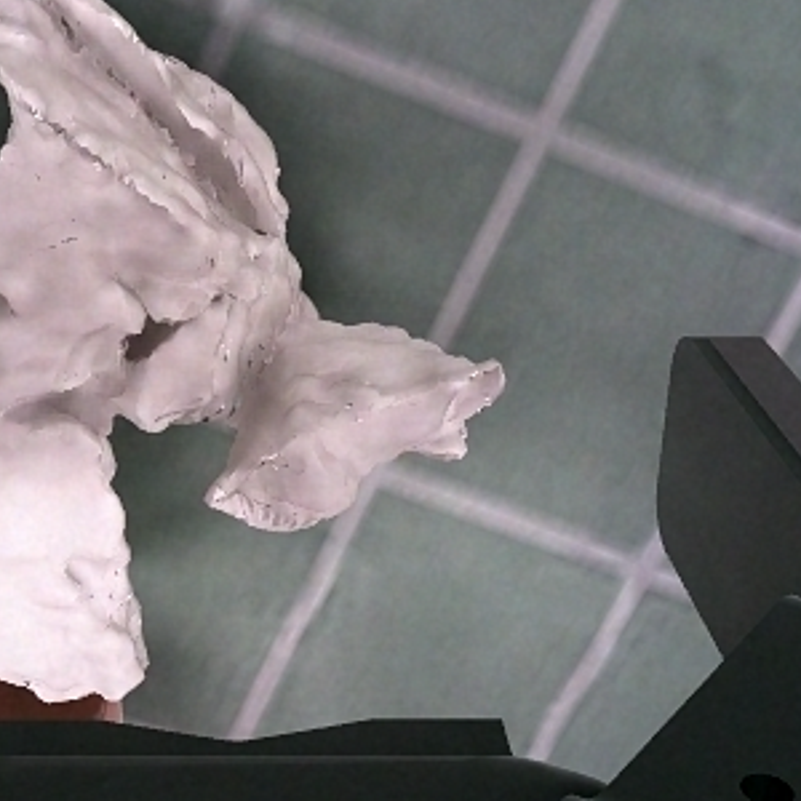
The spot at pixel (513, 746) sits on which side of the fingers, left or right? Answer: right
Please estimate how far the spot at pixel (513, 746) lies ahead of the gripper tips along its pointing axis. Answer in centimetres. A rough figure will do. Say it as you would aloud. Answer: four centimetres
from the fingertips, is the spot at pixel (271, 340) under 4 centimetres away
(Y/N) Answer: Y
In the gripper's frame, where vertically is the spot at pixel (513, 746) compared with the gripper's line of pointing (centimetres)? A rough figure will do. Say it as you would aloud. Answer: down: seven centimetres
